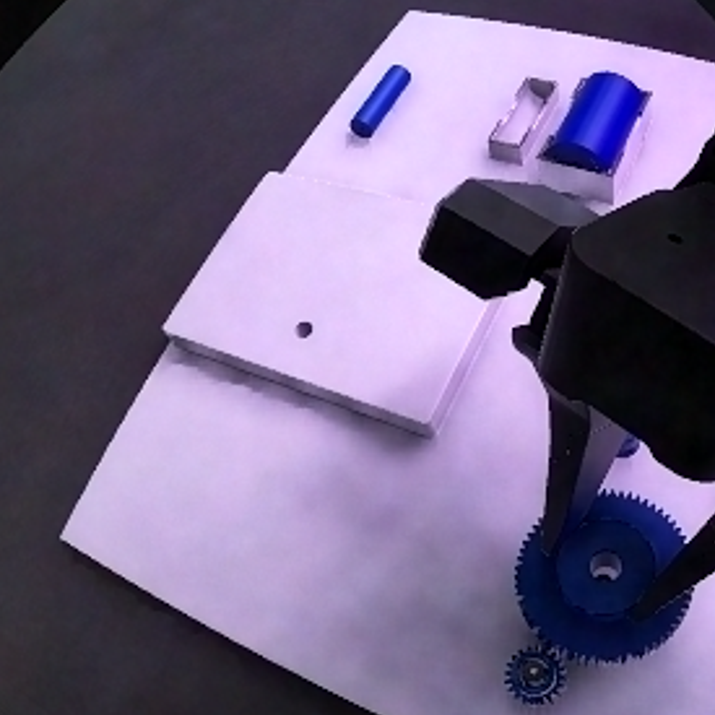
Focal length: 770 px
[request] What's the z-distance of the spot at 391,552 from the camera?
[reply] The depth of the spot at 391,552 is 29.9 cm.
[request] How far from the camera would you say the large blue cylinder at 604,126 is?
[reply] Looking through the camera, the large blue cylinder at 604,126 is about 34.1 cm away.
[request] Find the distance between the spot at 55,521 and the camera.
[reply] Looking through the camera, the spot at 55,521 is about 36.4 cm away.
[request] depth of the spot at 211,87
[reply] Relative to the camera, the spot at 211,87 sits at a depth of 50.5 cm.
